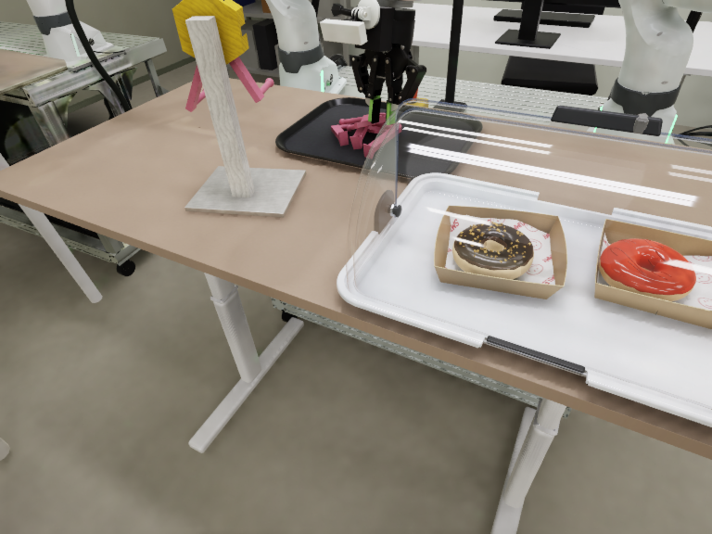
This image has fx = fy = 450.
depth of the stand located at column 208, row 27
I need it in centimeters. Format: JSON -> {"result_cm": 54.4}
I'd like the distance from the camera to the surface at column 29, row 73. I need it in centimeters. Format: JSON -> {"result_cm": 115.5}
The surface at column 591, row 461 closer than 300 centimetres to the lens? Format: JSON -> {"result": true}
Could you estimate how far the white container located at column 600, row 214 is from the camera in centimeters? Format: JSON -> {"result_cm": 37.4}
